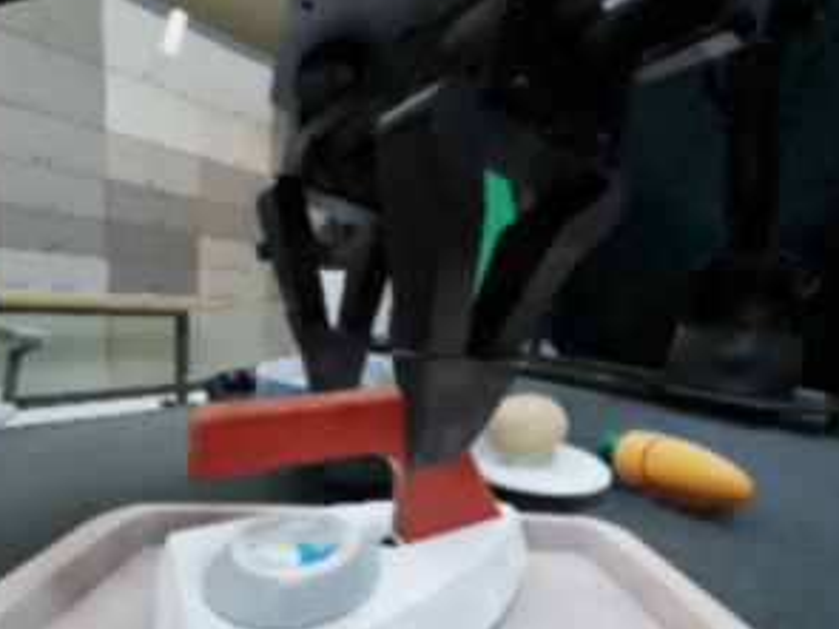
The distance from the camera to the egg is 0.273 m.
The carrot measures 0.034 m across.
